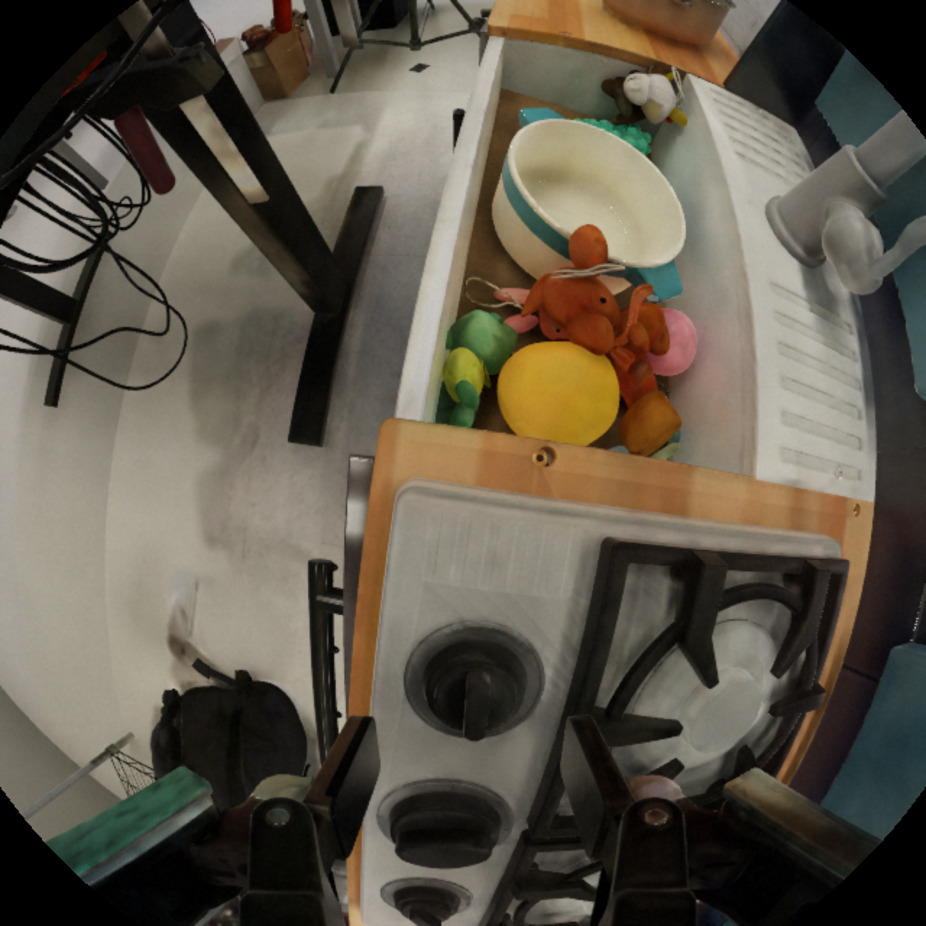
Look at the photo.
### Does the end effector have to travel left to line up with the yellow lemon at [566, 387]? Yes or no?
no

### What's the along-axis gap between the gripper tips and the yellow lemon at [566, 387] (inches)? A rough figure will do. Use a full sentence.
Ignoring sideways offset, the yellow lemon at [566, 387] is ahead of the fingertips along the approach axis by 3 in.

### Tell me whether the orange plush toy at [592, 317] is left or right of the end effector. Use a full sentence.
To line up with the orange plush toy at [592, 317], the gripper must shift right.

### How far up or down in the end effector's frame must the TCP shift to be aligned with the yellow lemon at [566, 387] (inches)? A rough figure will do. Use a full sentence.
For the arm to point straight at the yellow lemon at [566, 387], its up/down shift in the gripper's frame is 4 in up.

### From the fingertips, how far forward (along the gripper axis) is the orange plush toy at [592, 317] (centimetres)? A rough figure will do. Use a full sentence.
Looking down the gripper's axis, the fingertips are behind the orange plush toy at [592, 317] by 7 cm.

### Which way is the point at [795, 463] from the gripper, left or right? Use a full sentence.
Relative to my fingers, the point at [795, 463] is on my right.

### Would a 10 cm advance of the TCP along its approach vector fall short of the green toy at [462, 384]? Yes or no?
no

